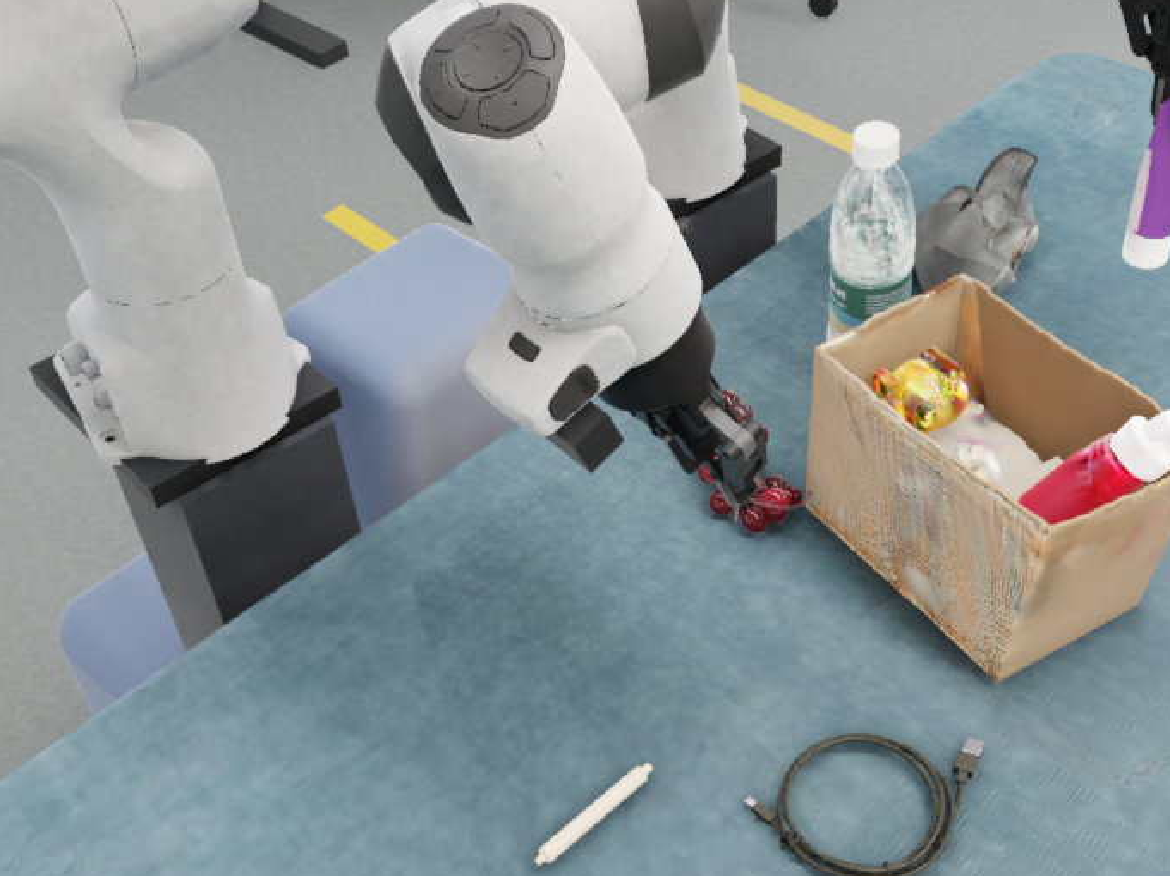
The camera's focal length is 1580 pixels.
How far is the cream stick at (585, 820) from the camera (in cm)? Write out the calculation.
Physical size ≈ 9.9 cm
Edges: (536, 863), (651, 764)
Apparent size = √((651 - 536)² + (863 - 764)²) = 152 px
Depth = focal length × physical size / apparent size = 1580 × 9.9 / 152 = 102.9 cm
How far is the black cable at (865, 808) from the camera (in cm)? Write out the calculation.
Physical size ≈ 13.0 cm
Edges: (745, 804), (956, 811)
Apparent size = √((956 - 745)² + (811 - 804)²) = 211 px
Depth = focal length × physical size / apparent size = 1580 × 13.0 / 211 = 97.3 cm
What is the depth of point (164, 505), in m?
1.256
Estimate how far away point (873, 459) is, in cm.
106.6
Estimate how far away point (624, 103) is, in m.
0.805
